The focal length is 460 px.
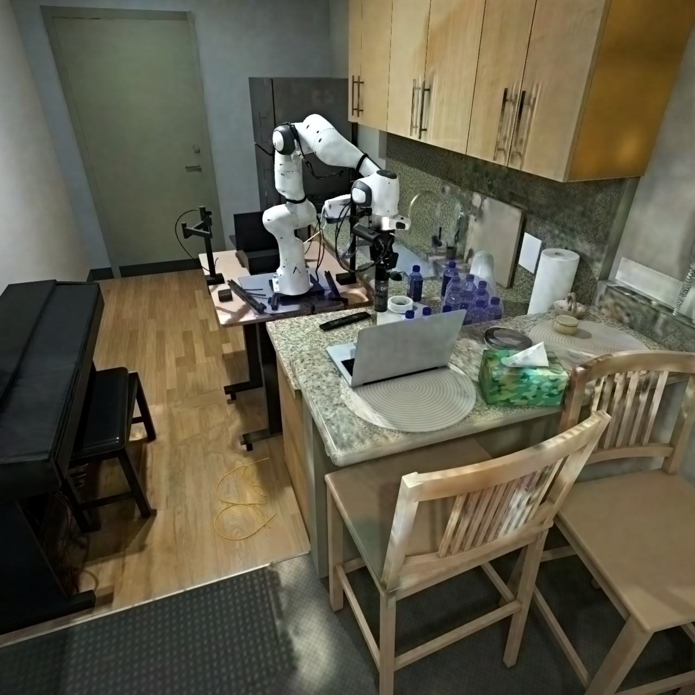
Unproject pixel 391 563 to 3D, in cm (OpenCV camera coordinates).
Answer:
(9.7, 48.0, 102.3)

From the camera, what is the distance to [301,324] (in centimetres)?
186.6

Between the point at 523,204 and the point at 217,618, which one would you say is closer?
the point at 217,618

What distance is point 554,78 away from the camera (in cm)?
139.0

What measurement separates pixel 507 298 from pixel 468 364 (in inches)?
31.97

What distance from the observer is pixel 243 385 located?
9.128 feet

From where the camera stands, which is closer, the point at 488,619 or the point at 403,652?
the point at 488,619

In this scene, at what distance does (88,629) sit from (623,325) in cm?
220.1

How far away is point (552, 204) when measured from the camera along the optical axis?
1856 mm

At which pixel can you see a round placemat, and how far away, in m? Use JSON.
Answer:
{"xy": [406, 412], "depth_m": 1.201}

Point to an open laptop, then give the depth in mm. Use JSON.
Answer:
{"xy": [440, 332], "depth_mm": 1261}

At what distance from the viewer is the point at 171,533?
79.26 inches

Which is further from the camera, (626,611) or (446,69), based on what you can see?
(446,69)

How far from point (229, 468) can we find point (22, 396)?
1.008 m

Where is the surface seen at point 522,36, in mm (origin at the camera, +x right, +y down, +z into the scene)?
(561, -1001, 1483)

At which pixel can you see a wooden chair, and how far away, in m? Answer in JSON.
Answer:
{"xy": [639, 524], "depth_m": 1.260}

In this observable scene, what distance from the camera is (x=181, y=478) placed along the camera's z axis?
228.5 cm

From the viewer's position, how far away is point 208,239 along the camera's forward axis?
2195mm

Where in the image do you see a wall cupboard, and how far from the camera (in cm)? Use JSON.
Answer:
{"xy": [510, 25], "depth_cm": 152.4}

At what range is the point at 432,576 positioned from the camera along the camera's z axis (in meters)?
1.141

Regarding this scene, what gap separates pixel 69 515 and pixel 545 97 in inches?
98.94
